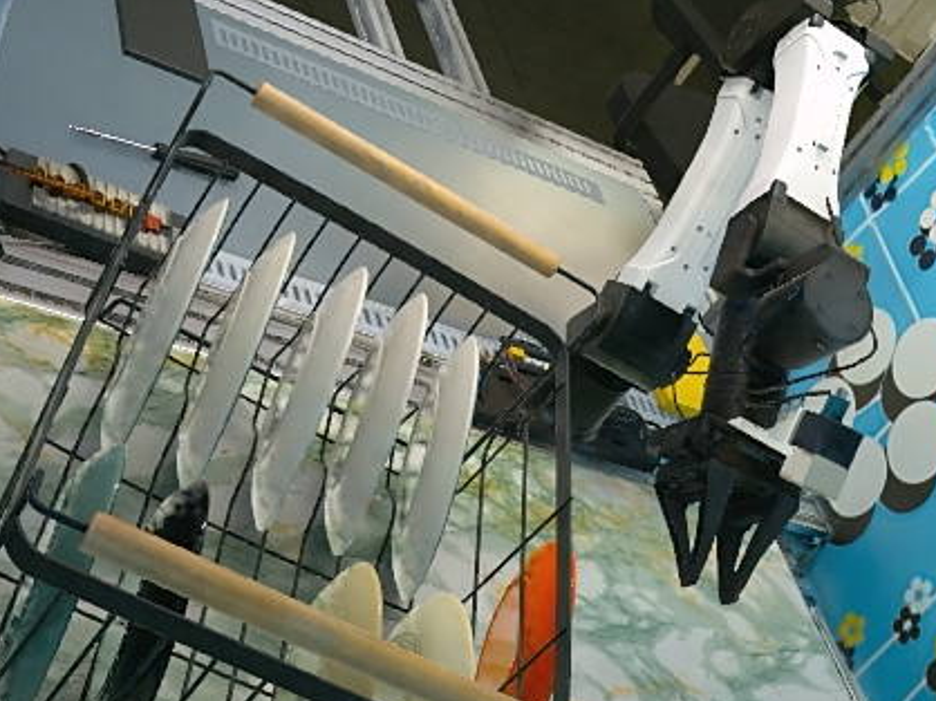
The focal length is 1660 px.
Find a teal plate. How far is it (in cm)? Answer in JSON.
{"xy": [27, 670], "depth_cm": 77.9}
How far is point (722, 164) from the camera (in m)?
1.345
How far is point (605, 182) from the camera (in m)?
1.879
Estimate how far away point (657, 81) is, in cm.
285.1
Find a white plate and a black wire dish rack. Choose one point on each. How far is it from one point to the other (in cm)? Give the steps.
White plate: at (435, 489), depth ≈ 103.3 cm
Black wire dish rack: at (144, 547), depth ≈ 72.4 cm
Difference in the image plane ≈ 8.4 cm
Depth difference = 103.3 - 72.4 = 30.9 cm
Total distance = √(difference in the image plane² + depth difference²) = √(8.4² + 30.9²) = 32.0 cm
